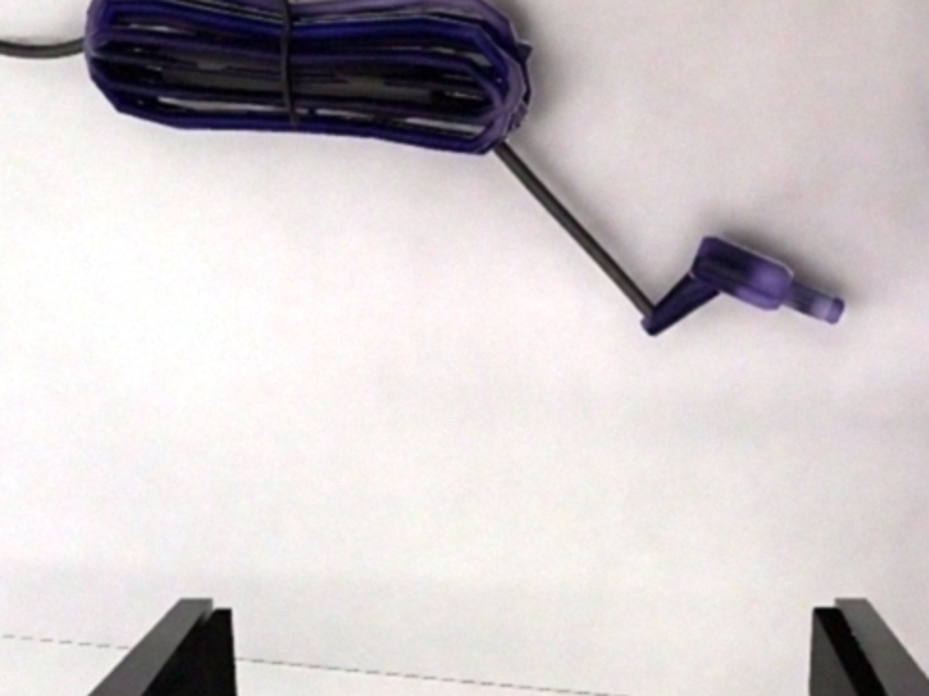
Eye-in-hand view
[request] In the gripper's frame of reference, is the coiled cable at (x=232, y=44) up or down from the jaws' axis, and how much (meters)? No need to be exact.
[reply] 0.08m up.
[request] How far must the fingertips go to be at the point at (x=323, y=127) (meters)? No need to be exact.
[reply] 0.12m.
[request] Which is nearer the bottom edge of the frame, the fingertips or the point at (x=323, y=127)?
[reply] The fingertips.
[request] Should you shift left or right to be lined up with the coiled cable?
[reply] Left.
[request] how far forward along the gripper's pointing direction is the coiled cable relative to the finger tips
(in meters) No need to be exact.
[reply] 0.09m.
